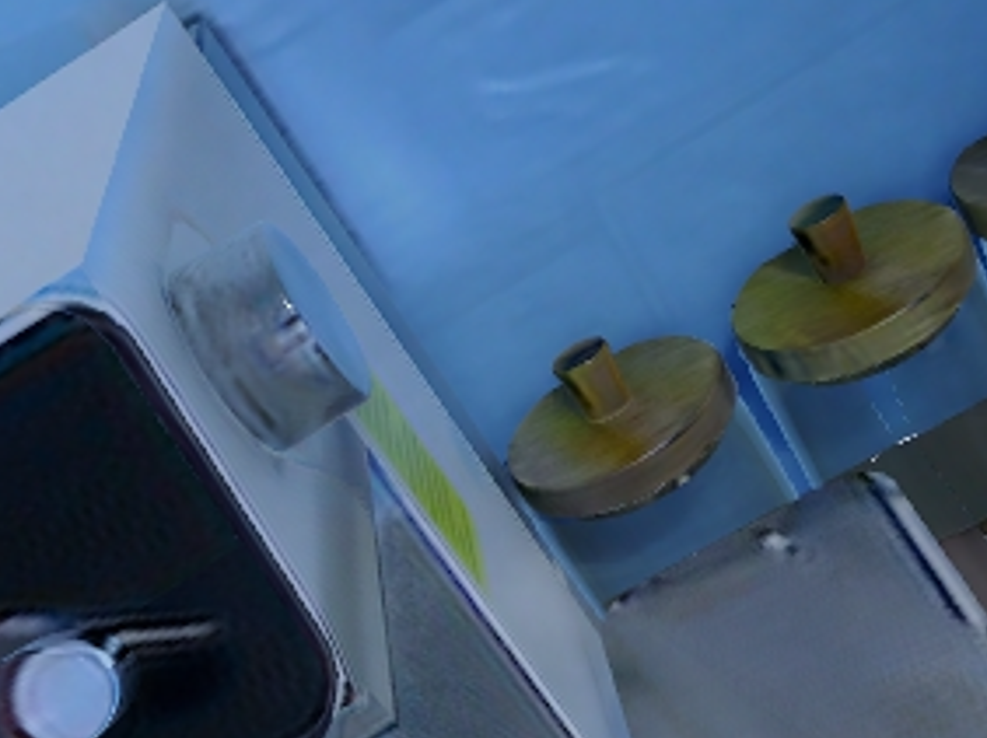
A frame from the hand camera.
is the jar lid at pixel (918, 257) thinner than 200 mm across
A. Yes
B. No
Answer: A.
